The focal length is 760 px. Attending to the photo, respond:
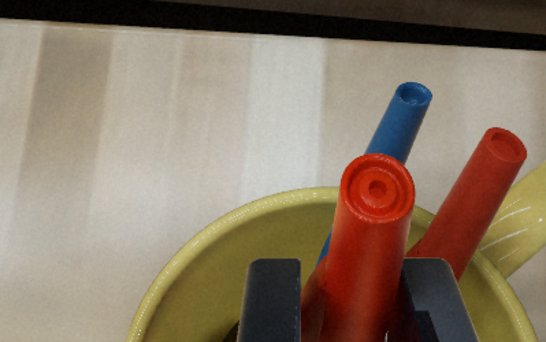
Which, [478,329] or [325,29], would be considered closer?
[478,329]

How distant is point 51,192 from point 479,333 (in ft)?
0.520

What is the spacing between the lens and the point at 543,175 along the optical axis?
0.539ft

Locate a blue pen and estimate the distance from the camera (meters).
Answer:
(397, 118), 0.133 meters

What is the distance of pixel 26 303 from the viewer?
0.255 m

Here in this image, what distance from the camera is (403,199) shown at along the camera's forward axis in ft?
0.254

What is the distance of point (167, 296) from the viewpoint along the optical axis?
6.15 inches

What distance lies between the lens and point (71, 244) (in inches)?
10.27

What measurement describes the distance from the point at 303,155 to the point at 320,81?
29mm

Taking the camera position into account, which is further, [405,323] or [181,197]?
[181,197]

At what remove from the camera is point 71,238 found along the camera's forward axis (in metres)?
0.261

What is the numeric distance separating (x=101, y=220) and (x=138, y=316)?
0.116 metres

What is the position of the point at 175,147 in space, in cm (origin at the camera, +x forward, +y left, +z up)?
(27.1, 3.5, 0.8)

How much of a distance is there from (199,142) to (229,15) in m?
0.107

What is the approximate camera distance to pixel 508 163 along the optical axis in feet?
0.415

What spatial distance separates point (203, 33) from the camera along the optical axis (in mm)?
285

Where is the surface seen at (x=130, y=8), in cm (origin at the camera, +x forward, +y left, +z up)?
(36.2, 6.7, 7.6)

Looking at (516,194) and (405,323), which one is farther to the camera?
(516,194)
